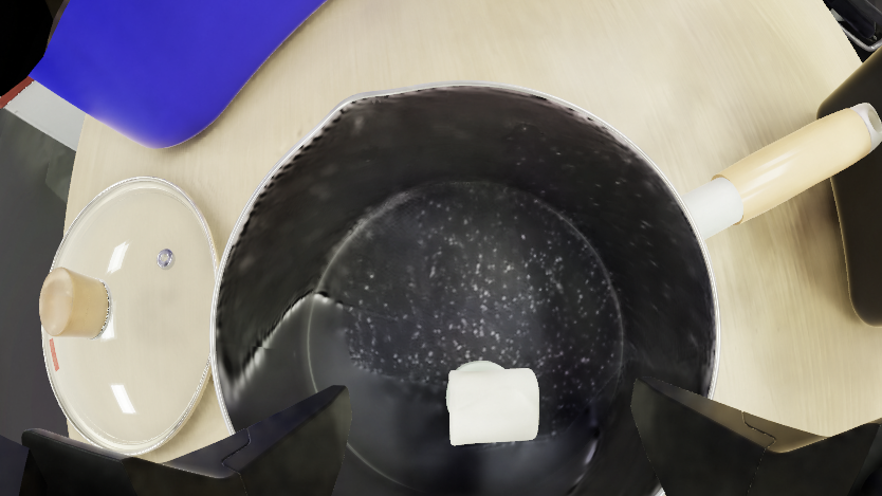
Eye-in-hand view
Input: Could a parallel gripper set to 0.04 m close around the marshmallow near 487,397?
Output: yes
Input: Which one is farther, camera-wise: the marshmallow near 487,397 or the glass pot lid?
Output: glass pot lid
Input: Estimate the true distance between the marshmallow near 487,397 and the glass pot lid near 143,348. Answer in metres.
Output: 0.177
